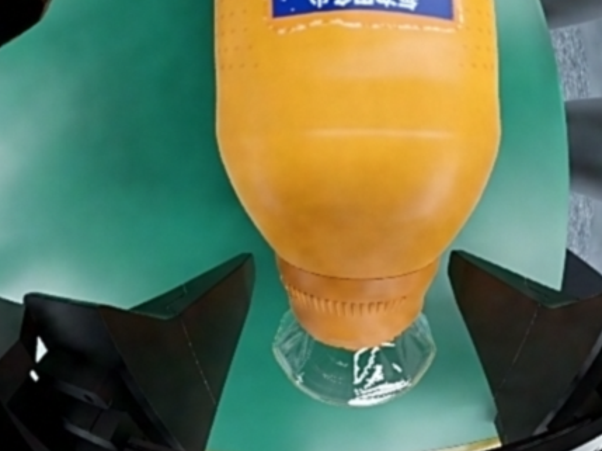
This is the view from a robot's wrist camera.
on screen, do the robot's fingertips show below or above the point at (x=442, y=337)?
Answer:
In the shot, the robot's fingertips are above the point at (x=442, y=337).
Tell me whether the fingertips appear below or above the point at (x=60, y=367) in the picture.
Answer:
The fingertips appear above the point at (x=60, y=367) in the picture.
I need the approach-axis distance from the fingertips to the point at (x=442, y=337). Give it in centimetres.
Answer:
The point at (x=442, y=337): 2.0 cm.
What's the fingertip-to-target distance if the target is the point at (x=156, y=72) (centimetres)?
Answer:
approx 13.3 cm
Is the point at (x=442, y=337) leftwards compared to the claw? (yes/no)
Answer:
no
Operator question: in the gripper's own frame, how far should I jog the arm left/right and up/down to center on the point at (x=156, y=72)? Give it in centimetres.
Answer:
You'd move 9.6 cm to the left and 8.2 cm up.
